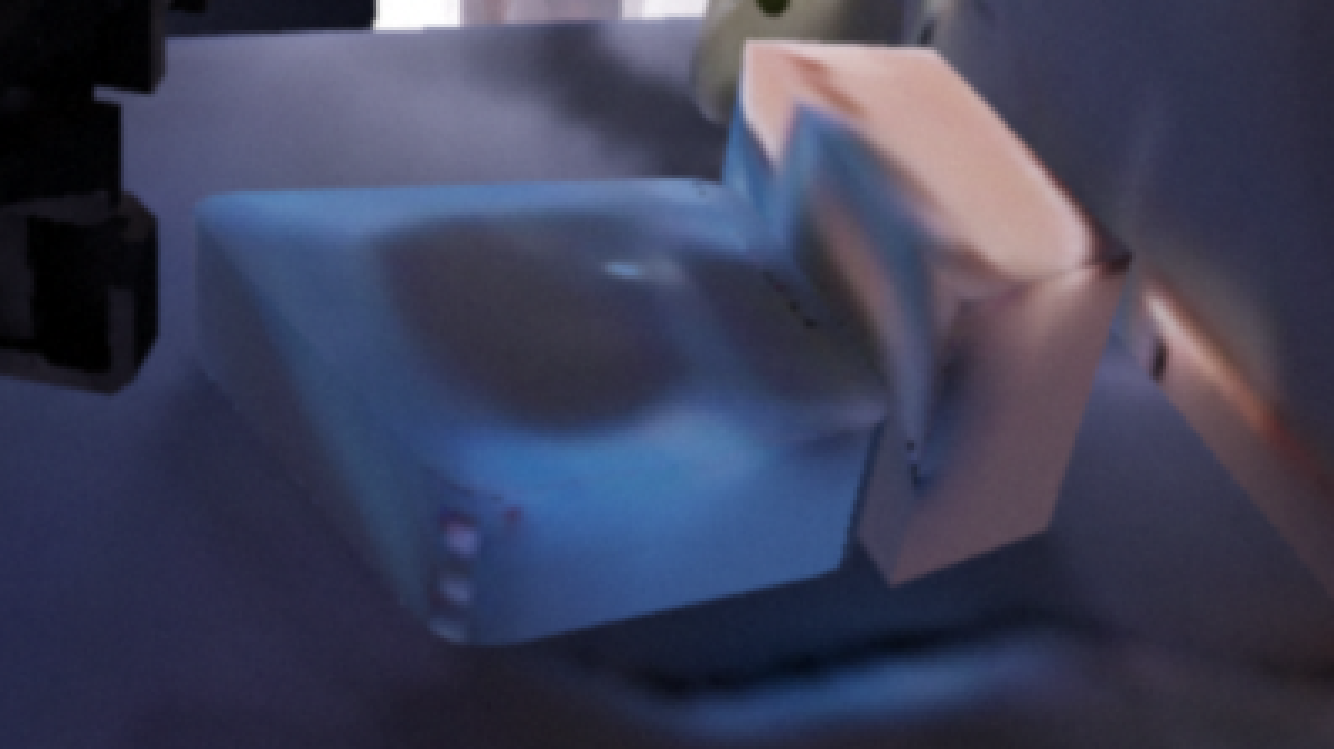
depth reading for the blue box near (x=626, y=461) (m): 0.51
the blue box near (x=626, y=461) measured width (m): 0.18
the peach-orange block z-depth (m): 0.54
